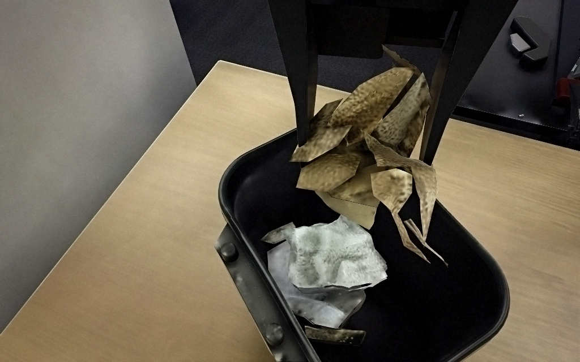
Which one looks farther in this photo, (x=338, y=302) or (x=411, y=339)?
(x=411, y=339)

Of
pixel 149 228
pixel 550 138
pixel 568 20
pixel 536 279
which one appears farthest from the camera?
pixel 568 20

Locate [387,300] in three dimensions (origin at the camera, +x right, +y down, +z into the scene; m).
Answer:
(0.093, 0.115, 0.405)

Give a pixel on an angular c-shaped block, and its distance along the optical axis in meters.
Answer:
(536,50), 0.623 meters

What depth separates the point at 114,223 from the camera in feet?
1.579

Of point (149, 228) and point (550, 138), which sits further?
point (550, 138)

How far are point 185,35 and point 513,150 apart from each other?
1749 mm

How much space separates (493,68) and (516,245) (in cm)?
32.3

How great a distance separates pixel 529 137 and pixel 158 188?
1.402 metres

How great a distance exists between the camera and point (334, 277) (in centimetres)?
29.2

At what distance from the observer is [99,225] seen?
18.95 inches

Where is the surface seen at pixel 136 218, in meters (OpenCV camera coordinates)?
(-0.176, 0.043, 0.483)

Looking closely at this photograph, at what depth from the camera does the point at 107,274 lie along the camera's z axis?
1.461 feet

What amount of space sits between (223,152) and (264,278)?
297 millimetres

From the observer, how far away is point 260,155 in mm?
320

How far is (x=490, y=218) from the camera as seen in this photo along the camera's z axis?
1.486ft

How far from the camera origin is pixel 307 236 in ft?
0.958

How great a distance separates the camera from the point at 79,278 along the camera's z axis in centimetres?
44.5

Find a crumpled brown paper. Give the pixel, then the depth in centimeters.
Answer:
(344,167), 22.5 centimeters

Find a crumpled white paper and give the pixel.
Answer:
[325, 258]
